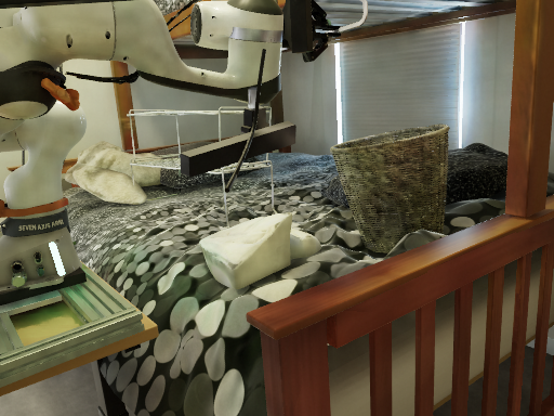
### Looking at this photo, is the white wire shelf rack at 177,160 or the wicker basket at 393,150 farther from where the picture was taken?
The white wire shelf rack.

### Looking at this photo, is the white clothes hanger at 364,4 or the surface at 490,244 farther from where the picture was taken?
The white clothes hanger at 364,4.

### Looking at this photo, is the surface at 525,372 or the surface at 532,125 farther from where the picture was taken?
The surface at 525,372.

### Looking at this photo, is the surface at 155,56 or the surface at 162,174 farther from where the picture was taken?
The surface at 162,174.

